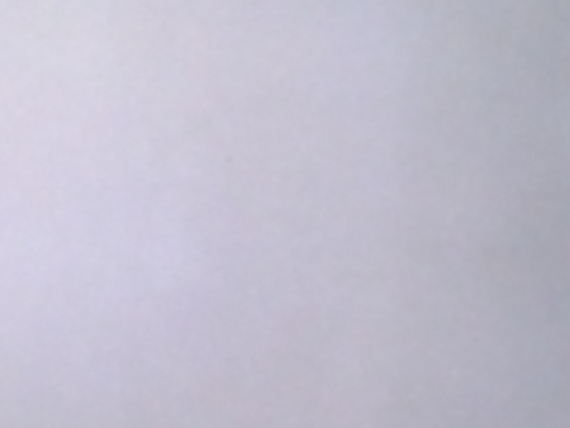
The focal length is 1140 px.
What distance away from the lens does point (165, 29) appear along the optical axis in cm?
27.5

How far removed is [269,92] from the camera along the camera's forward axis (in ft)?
0.891

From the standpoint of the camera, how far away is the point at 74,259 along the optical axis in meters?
0.249

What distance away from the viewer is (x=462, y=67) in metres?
0.281

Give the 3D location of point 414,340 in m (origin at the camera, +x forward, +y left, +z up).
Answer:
(0.252, -0.028, -0.028)

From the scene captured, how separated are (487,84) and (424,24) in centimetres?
2.1

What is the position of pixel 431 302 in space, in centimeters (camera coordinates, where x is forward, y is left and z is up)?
(25.6, -3.2, -2.0)

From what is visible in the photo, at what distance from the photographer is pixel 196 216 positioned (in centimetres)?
25.7

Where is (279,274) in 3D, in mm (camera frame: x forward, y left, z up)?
(254, 1, -13)

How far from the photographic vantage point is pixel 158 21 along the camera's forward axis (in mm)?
275

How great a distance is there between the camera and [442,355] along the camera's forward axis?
0.825 ft

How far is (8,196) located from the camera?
252mm

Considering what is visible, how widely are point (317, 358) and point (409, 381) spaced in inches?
0.78

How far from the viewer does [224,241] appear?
25.5 centimetres

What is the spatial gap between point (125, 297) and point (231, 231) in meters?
0.028
